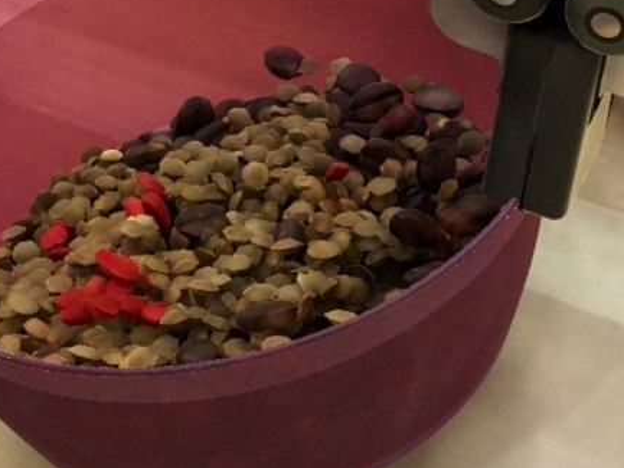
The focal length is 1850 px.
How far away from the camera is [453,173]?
1.038 ft

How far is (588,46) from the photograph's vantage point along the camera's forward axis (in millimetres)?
238

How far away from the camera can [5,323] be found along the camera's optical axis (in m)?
0.314

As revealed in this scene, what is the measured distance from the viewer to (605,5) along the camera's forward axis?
0.761ft

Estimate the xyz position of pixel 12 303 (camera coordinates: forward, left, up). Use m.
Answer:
(0.310, 0.051, -0.012)

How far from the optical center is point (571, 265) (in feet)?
1.161

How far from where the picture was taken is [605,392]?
0.330m

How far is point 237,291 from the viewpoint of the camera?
309 mm

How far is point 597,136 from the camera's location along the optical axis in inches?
10.75

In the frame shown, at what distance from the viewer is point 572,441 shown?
1.061 feet
